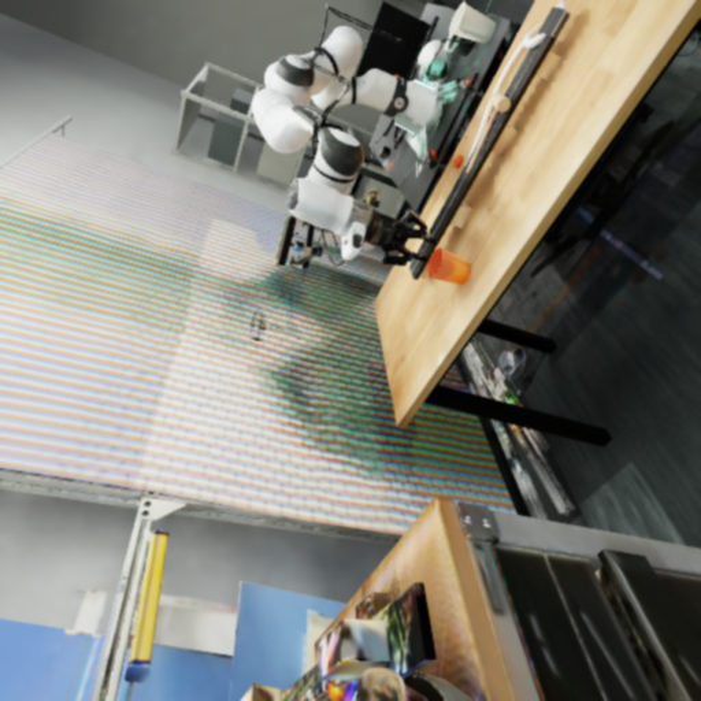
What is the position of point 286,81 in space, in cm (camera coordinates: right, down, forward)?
(-16.6, -70.1, 126.2)

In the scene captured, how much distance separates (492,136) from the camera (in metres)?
1.14

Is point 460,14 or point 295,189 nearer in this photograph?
point 295,189

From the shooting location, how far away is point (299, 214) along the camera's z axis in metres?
1.05

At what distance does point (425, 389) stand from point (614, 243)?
1.03 meters

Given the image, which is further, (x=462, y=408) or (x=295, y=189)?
(x=462, y=408)

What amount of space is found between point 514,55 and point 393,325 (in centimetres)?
79.9

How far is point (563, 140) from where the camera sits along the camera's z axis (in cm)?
97.1

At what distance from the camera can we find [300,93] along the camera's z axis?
128.9 centimetres

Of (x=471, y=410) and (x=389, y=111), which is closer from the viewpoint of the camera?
(x=471, y=410)

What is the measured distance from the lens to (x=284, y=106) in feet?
3.92

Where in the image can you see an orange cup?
[444, 264]

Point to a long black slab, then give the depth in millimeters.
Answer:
[503, 138], 1149 millimeters

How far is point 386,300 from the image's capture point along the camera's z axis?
5.546 feet

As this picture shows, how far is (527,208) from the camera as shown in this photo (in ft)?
3.37

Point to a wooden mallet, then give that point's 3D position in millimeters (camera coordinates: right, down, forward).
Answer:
[503,102], at (342, -556, 1085)

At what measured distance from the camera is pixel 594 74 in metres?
0.93

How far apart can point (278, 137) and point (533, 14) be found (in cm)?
71.5

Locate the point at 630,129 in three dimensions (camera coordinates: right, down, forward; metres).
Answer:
(1.021, -0.807, 1.768)

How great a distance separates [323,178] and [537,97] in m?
0.52

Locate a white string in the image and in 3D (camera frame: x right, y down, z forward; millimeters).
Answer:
(527,43), at (387, -671, 1057)
